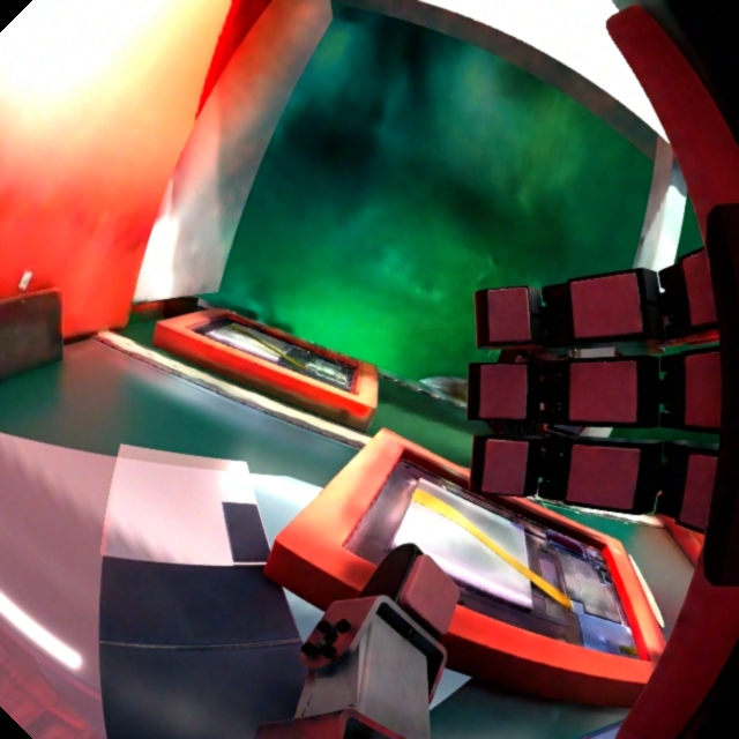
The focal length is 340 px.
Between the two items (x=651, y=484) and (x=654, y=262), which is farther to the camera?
(x=654, y=262)

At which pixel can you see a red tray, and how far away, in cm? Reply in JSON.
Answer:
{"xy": [364, 396], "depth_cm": 46.2}

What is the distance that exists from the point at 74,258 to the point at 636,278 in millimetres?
469

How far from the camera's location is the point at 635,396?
0.102 meters

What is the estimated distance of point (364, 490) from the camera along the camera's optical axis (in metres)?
0.247

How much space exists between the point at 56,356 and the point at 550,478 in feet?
1.437

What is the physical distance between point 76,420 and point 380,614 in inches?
11.21

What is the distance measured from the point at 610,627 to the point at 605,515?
13.07 inches

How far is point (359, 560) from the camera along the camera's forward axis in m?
0.177

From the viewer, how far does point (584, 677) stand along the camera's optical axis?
0.121 meters

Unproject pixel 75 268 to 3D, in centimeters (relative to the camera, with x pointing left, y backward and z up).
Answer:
(33.0, -27.6, 11.4)

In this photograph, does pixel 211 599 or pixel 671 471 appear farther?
pixel 211 599

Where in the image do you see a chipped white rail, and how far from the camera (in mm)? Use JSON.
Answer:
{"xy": [269, 407], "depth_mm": 392}

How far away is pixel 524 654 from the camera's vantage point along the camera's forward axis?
5.32 inches

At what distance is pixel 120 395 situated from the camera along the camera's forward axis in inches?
10.97

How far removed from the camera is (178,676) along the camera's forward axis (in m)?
0.095

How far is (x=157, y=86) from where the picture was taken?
24.8 centimetres

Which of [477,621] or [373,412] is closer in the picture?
[477,621]

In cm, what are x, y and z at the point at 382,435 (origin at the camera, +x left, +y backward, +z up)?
(-1.4, -35.1, -6.9)
